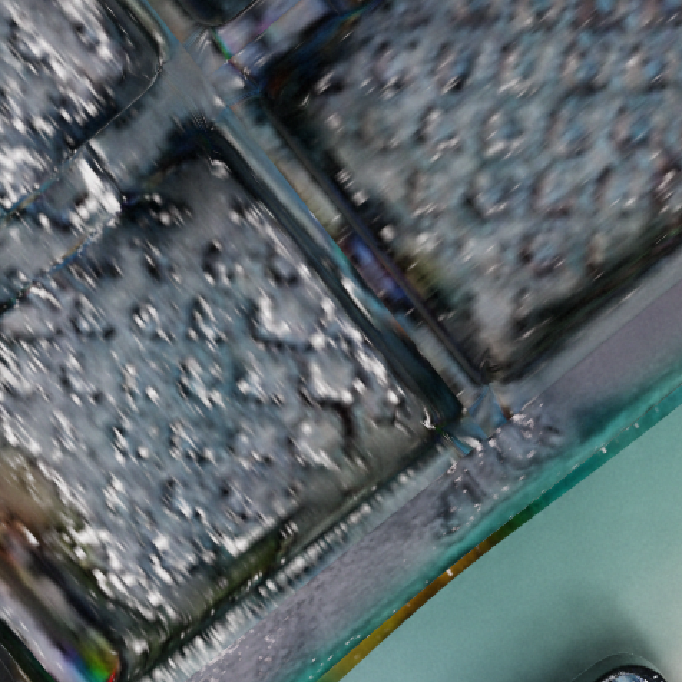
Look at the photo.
The spot at <321, 456> and the spot at <238, 106>: distance (cm)? Answer in JSON.

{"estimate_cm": 4.0}

Give the depth of the spot at <121, 169> relative to the camera. Measure in cm. Answer in JSON.

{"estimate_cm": 13.1}

Report the point-to-point distance between the spot at <121, 169> and the spot at <308, 108>. Measure in cm. Answer in JSON.

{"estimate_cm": 2.2}

Can you tell how far the spot at <211, 611> is from the camera (cm)? Answer in JSON.

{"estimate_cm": 13.8}

Say the depth of the spot at <321, 456>. Measure in cm. Answer in JSON.

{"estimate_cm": 13.9}

Report the depth value at the spot at <155, 333>. Measure in cm. Answer in JSON.

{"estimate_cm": 13.9}

What's the 3D distance the spot at <400, 493> to the spot at <211, 611> (cm)? Answer in JSON.

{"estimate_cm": 2.7}

